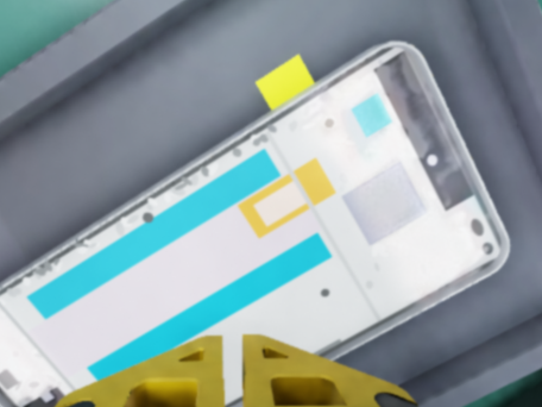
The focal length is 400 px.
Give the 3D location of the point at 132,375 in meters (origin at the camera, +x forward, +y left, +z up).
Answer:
(0.068, 0.024, -0.029)

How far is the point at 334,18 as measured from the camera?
0.111 metres

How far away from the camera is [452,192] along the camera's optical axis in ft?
0.405

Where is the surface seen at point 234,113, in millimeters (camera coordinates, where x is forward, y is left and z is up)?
(115, 11, 26)

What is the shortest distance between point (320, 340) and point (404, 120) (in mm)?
72

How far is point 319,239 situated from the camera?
0.122 metres

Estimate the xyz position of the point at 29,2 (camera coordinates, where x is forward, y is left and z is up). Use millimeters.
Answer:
(104, 67, 55)

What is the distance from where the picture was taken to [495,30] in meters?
0.112

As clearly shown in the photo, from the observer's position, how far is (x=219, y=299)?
0.124 meters

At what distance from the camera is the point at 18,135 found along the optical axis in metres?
0.109

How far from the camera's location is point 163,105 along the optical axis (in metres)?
0.112

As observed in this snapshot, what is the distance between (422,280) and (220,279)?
0.205 ft

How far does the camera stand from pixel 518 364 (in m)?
0.137

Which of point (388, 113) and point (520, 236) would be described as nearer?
point (388, 113)

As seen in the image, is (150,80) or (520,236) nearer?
(150,80)

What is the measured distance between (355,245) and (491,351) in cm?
6.1

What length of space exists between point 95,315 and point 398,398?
0.093 meters

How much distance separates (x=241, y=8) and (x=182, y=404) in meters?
0.096

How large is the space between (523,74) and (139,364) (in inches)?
4.62

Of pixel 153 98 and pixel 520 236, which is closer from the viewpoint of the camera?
pixel 153 98

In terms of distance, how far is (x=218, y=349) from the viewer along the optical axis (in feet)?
0.261
